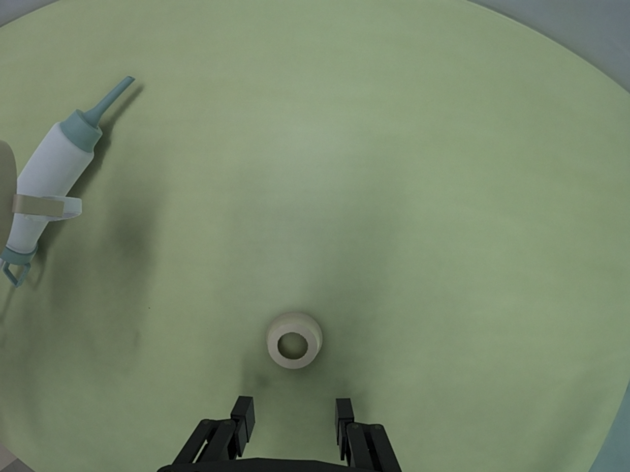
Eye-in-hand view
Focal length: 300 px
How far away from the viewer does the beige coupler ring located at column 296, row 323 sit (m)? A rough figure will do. 0.17 m
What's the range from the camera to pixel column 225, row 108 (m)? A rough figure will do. 0.18 m
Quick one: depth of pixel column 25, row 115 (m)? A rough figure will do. 0.18 m
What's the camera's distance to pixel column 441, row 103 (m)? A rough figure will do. 0.19 m
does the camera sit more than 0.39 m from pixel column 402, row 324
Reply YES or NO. NO
